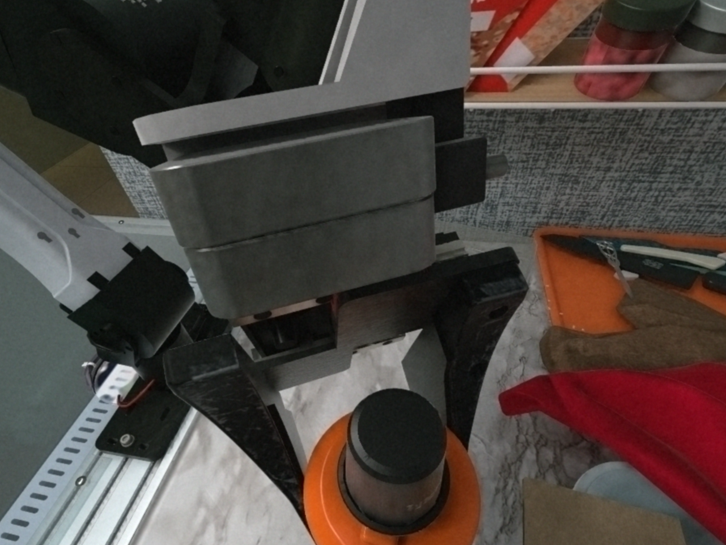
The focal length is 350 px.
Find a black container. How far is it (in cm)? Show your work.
Position in the image: (395, 467)
Endpoints: (346, 455), (444, 459)
Span in pixels = sqrt((444 - 346)^2 + (459 - 455)^2) = 98 px
Real span: about 2.5 cm
Depth = focal length * real span / span in pixels = 350 * 2.5 / 98 = 8.9 cm
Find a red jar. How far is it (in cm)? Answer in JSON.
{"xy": [621, 48], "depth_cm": 29.0}
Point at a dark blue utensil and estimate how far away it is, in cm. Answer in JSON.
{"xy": [638, 242], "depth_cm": 49.2}
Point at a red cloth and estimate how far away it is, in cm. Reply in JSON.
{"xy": [706, 404], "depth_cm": 25.6}
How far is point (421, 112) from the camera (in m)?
0.062
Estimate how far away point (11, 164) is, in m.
0.248
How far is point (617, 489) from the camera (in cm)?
27.2
